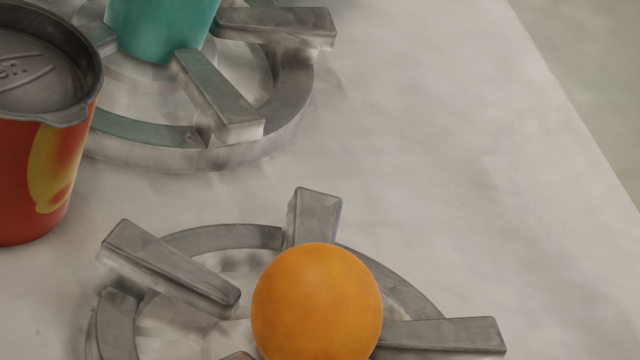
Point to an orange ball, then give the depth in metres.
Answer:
[340, 319], 0.765 metres

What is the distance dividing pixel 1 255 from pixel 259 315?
3.83 inches

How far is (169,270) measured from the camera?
79.4 centimetres

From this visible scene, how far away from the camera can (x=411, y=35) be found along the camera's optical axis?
0.984 metres

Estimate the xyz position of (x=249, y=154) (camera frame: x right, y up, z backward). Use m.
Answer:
(-0.026, 0.009, -0.886)

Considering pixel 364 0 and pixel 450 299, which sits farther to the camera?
pixel 364 0

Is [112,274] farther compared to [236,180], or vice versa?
[236,180]

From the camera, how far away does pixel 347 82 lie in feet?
3.104

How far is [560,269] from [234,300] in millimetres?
153

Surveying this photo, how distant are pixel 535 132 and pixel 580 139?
1.9cm

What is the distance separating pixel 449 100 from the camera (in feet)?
3.136

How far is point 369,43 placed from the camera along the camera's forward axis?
0.971m

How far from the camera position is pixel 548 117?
0.966 m

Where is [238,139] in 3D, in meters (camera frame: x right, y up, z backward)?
(-0.029, 0.015, -0.866)

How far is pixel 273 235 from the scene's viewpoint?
2.769ft

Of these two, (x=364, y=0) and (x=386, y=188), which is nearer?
(x=386, y=188)

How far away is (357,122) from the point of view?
0.928 metres

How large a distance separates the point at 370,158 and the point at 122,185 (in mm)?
103
